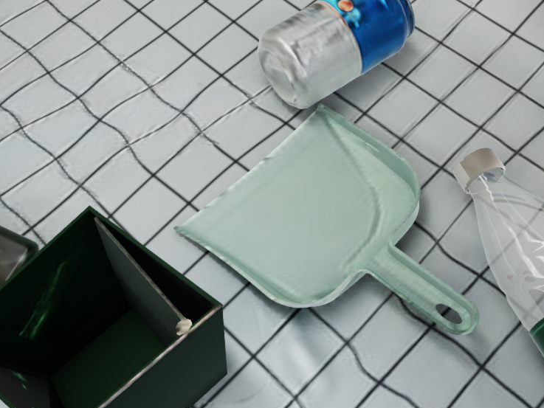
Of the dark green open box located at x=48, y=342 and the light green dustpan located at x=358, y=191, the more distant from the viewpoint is the light green dustpan.
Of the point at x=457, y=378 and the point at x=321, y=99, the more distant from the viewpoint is the point at x=321, y=99.
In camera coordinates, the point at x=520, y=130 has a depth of four hundred eighty-seven millimetres.
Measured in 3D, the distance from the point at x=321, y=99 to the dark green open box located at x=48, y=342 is two hundred seventy millimetres.
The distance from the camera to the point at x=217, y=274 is four hundred fifty-nine millimetres.
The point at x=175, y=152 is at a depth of five hundred thirteen millimetres.
